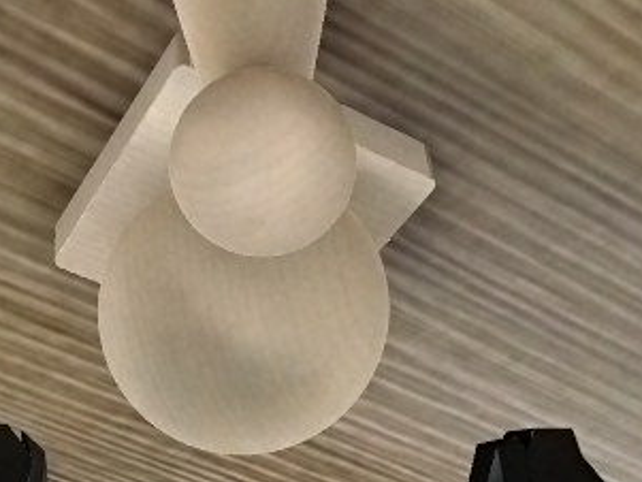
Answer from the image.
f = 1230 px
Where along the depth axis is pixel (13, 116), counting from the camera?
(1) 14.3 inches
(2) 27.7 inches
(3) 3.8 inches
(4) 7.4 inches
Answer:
4
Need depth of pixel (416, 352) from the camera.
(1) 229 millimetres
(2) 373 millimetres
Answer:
1
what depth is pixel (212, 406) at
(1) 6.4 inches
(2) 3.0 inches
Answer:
1
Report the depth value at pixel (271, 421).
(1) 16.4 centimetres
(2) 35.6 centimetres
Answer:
1
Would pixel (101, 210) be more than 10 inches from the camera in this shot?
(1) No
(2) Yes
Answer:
1
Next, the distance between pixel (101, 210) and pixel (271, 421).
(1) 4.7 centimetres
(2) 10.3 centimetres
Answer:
1
